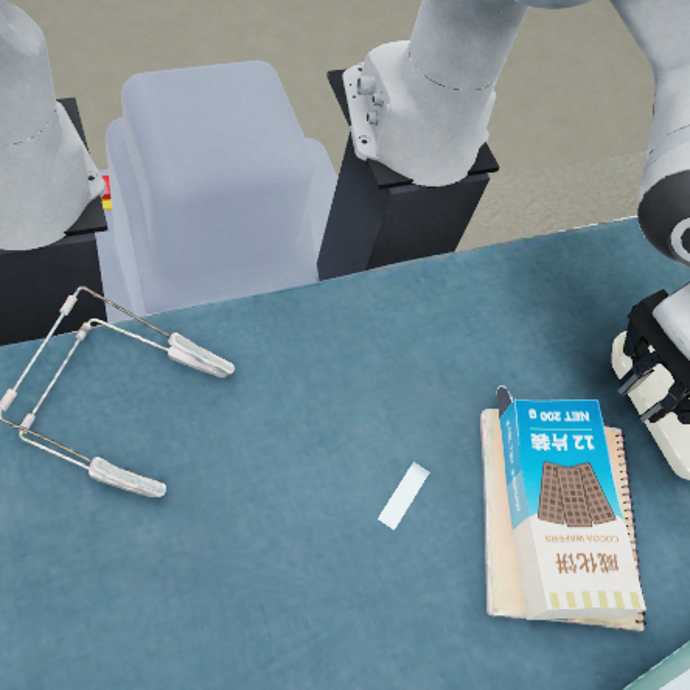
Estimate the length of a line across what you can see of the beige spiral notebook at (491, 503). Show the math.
Real size ≈ 20.3 cm
Opposite edges: (480, 420), (507, 616)
Apparent size = √((507 - 480)² + (616 - 420)²) = 198 px
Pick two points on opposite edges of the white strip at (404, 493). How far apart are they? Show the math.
Real size ≈ 7.0 cm
Opposite edges: (385, 525), (421, 467)
Apparent size = √((421 - 385)² + (525 - 467)²) = 68 px
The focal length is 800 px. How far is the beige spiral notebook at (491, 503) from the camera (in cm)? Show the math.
Depth = focal length × real size / apparent size = 800 × 20.3 / 198 = 82.0 cm
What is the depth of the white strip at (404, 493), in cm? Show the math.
Depth = focal length × real size / apparent size = 800 × 7.0 / 68 = 82.4 cm
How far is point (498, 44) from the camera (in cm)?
84.5
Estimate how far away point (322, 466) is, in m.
0.80
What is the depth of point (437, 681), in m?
0.71
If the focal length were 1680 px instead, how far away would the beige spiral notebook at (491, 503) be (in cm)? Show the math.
Depth = focal length × real size / apparent size = 1680 × 20.3 / 198 = 172.2 cm
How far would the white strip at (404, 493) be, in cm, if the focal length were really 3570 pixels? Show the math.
Depth = focal length × real size / apparent size = 3570 × 7.0 / 68 = 367.5 cm
